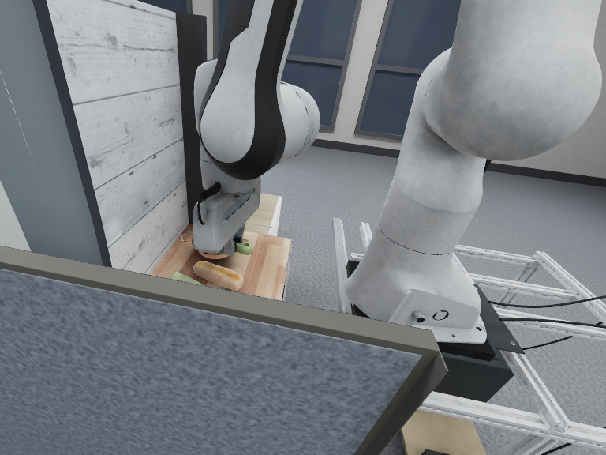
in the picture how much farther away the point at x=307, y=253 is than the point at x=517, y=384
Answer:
18 in
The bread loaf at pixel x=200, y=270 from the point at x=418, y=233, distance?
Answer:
14 in
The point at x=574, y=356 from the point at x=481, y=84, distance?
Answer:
64 in
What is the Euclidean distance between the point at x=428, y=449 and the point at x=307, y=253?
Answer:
39 in
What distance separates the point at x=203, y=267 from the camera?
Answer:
19 in
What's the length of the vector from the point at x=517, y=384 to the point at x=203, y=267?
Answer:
51 in
